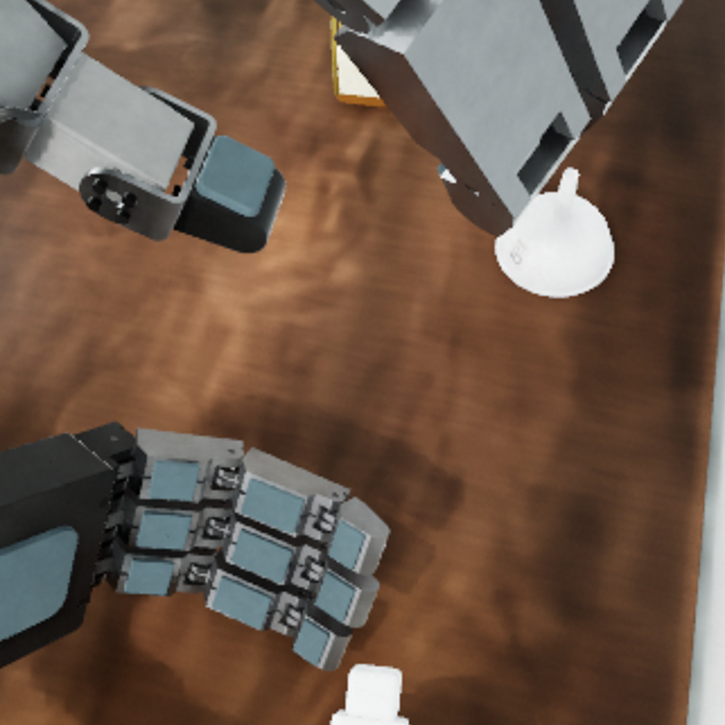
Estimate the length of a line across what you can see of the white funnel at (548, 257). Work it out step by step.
True span ≈ 7.3 cm
Opposite edges: (520, 286), (597, 210)
Span in the image = sqrt((597 - 520)^2 + (286 - 210)^2) = 108 px
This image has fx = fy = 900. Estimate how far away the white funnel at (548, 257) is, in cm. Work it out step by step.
Depth = focal length * true span / span in the image = 900 * 7.3 / 108 = 60.8 cm
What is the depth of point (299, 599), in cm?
48.0
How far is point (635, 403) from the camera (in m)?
0.578
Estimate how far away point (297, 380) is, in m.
0.596
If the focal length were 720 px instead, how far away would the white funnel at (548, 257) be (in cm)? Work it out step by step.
Depth = focal length * true span / span in the image = 720 * 7.3 / 108 = 48.7 cm
